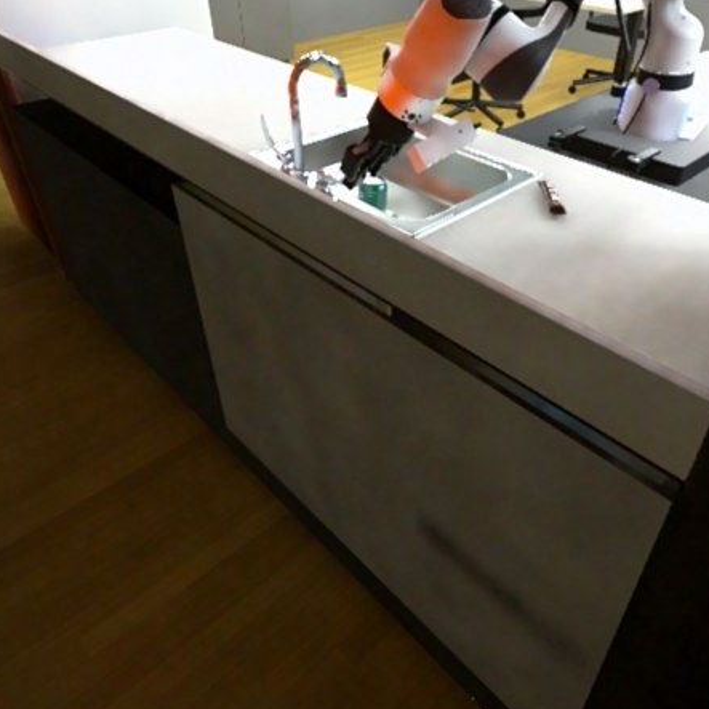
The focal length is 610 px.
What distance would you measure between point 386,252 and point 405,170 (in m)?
0.651

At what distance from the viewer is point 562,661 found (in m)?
0.941

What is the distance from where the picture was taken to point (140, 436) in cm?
185.2

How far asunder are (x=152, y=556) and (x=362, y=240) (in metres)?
1.081

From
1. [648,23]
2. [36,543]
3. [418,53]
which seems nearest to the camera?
[418,53]

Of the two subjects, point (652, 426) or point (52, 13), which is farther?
point (52, 13)

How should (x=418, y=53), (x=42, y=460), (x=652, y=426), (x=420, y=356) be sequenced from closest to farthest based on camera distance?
(x=652, y=426)
(x=418, y=53)
(x=420, y=356)
(x=42, y=460)

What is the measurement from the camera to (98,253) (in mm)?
1942

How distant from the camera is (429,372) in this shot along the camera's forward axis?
85.7 centimetres

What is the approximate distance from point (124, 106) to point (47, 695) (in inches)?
47.09

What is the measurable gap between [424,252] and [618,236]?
1.352 ft

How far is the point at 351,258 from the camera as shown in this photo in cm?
87.2

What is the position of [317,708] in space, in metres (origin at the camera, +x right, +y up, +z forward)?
(-0.068, -0.694, 1.279)

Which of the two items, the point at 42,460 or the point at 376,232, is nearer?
the point at 376,232

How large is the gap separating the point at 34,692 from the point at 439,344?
3.700ft

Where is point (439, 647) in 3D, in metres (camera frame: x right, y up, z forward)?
(0.175, -0.589, 1.282)

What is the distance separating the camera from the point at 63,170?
1825mm

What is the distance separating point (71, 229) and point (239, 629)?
1.390 metres

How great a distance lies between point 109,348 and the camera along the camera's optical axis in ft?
7.111

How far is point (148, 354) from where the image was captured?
2031 millimetres

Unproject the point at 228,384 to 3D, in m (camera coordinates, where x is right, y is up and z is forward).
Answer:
(-0.309, -0.071, 1.555)

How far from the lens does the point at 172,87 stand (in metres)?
1.629
